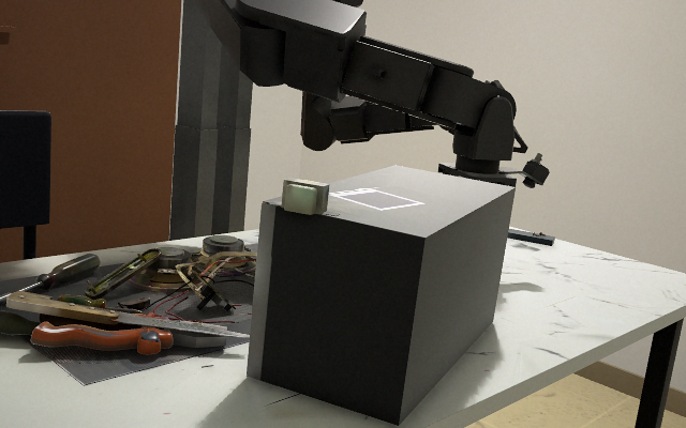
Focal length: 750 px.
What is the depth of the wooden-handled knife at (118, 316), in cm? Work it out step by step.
Physical size ≈ 21.4 cm
Edge pixels: (6, 298), (246, 338)
Size in pixels = sqrt((246 - 6)^2 + (338 - 298)^2) = 243 px
Distance = focal length * physical size / size in pixels = 750 * 21.4 / 243 = 66.0 cm
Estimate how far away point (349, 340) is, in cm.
58.4
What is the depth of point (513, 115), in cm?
95.3
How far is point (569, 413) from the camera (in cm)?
241.3
